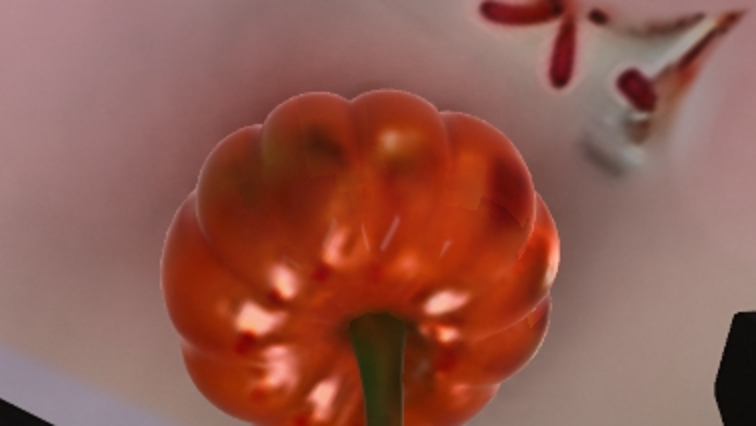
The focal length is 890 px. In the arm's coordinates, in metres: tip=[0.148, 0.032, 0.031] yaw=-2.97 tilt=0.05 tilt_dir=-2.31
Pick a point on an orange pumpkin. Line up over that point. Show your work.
Orange pumpkin: pixel (399, 311)
Where the gripper would land: (303, 45)
Error right in the picture ≈ 0.016 m
Error up in the picture ≈ -0.037 m
Picture right, in the arm's axes = (cos(yaw), sin(yaw)) = (cos(-2.97), sin(-2.97)) = (-0.985, -0.171)
Picture up, in the arm's axes = (-sin(yaw), cos(yaw)) = (0.171, -0.985)
Move = error right × picture right + error up × picture up = 0.016 × (-0.985, -0.171) + (-0.037) × (0.171, -0.985) = (-0.022, 0.034) m
New position = tip + move = (0.148, 0.032) + (-0.022, 0.034) = (0.126, 0.066) m
Distance to move = √((-0.022)² + 0.034²) = 0.040 m
Lined up already (within 0.02 m)? 0.040 ≥ 0.02, so no
